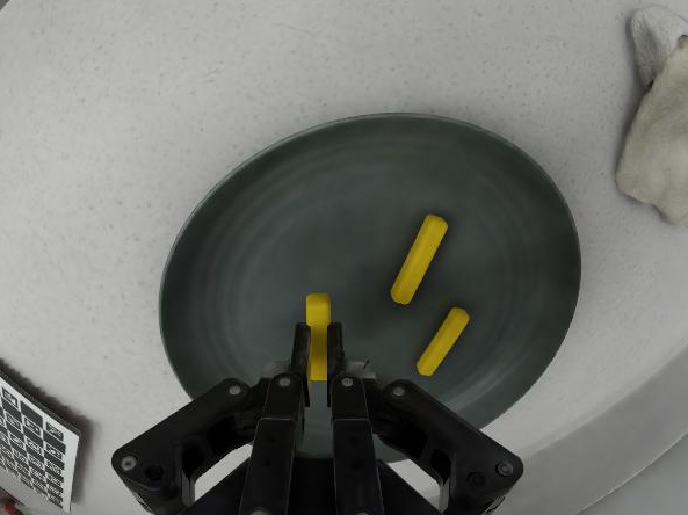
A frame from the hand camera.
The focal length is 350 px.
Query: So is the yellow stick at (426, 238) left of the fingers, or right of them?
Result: Right.
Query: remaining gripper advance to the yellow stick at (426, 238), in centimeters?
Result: 2.6 cm from the fingertips.
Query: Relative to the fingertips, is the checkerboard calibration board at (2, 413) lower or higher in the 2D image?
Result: In the 2D image, the checkerboard calibration board at (2, 413) appears lower than the fingertips.
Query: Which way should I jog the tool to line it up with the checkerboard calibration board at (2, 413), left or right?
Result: That's left.
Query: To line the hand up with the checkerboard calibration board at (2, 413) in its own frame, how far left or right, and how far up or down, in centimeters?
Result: You'd move 36.6 cm left and 17.4 cm down.
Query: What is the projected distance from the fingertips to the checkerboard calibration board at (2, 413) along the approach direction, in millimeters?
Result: Estimated 11 mm.
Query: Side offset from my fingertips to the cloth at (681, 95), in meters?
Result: 0.224 m right, roughly.
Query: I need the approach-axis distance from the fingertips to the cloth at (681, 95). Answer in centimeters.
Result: 0.9 cm in the pointing direction.
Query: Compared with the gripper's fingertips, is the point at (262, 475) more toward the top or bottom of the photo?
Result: The point at (262, 475) is nearer the bottom of the photo than the gripper's fingertips.
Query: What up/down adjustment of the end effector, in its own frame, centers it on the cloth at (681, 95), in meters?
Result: Move the gripper 0.141 m up.
